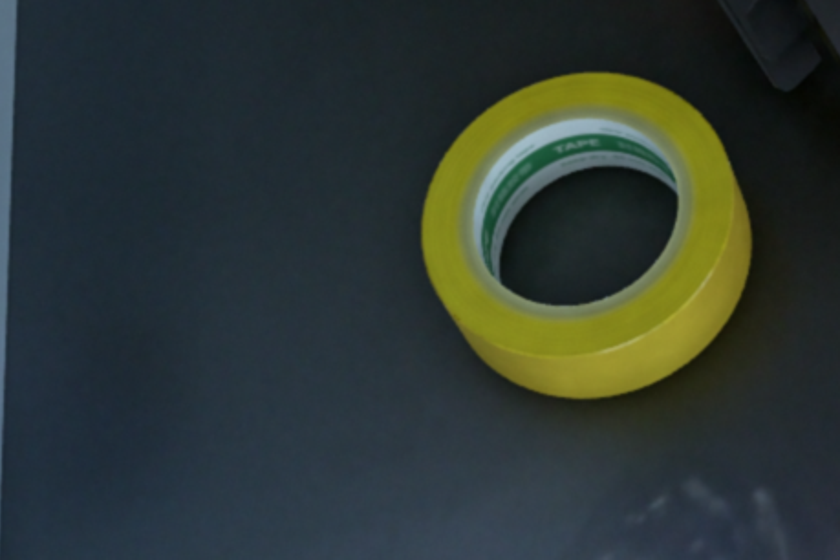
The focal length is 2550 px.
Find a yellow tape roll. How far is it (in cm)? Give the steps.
Position in the image: (526, 119)
Opposite edges: (515, 91), (660, 380)
Size in pixels = sqrt((660 - 515)^2 + (380 - 91)^2) = 323 px
True size: about 12.3 cm
Distance = focal length * true size / size in pixels = 2550 * 12.3 / 323 = 97.1 cm
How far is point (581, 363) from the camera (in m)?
0.906
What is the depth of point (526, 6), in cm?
102.3
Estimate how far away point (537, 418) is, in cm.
93.6
